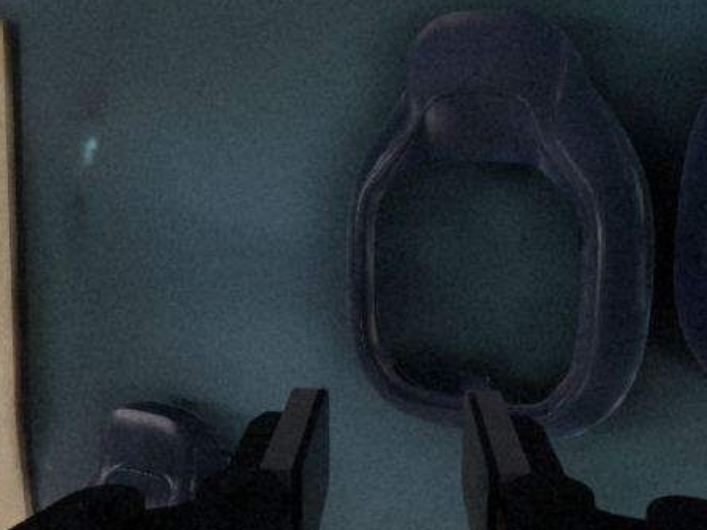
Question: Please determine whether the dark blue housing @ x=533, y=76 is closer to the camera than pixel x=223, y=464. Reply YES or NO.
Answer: YES.

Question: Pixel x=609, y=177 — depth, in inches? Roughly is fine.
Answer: Around 8 in.

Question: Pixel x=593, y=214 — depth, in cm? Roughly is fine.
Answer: Around 19 cm.

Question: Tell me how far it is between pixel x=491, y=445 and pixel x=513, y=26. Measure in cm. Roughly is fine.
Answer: Around 12 cm.

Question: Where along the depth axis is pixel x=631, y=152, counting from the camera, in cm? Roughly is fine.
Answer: Around 21 cm.

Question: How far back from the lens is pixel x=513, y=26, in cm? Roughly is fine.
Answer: Around 20 cm.

